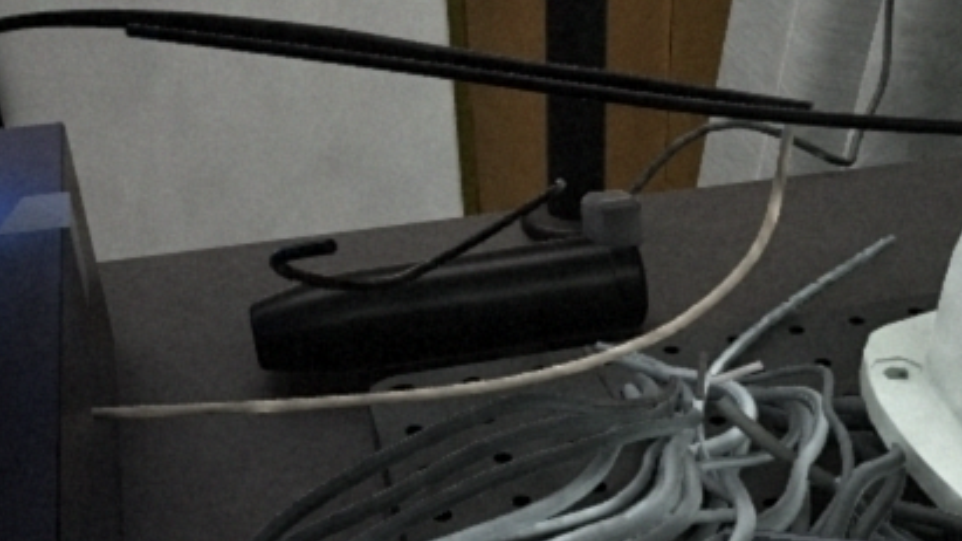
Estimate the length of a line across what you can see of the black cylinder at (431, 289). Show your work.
True span ≈ 14.8 cm
Opposite edges: (250, 317), (641, 257)
Apparent span = √((641 − 250)² + (317 − 257)²) = 396 px
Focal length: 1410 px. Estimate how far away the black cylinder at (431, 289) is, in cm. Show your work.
Distance from the camera = focal length × true span ÷ apparent span = 1410 × 14.8 ÷ 396 = 52.7 cm
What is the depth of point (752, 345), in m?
0.534
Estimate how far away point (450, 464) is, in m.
0.416
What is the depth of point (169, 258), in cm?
62.8
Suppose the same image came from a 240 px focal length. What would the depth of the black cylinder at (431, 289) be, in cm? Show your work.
Distance from the camera = focal length × true span ÷ apparent span = 240 × 14.8 ÷ 396 = 9.0 cm
